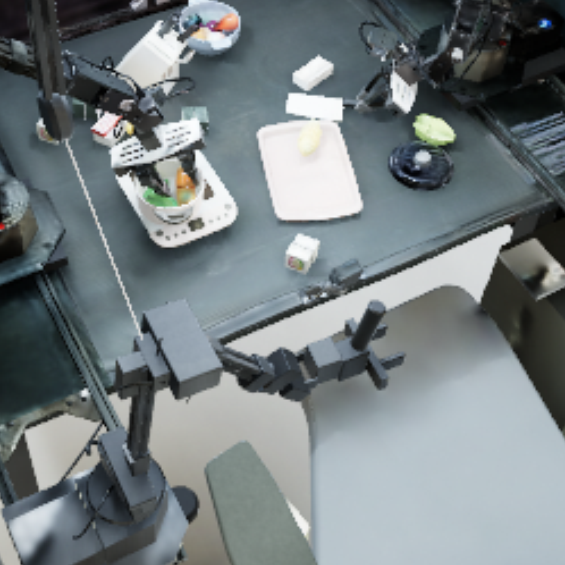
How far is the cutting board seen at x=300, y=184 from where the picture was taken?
1.78 meters
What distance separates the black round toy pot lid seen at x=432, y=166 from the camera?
1.81 meters
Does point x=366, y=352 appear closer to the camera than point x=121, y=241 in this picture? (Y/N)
Y
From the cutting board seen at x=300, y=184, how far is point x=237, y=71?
0.31 meters
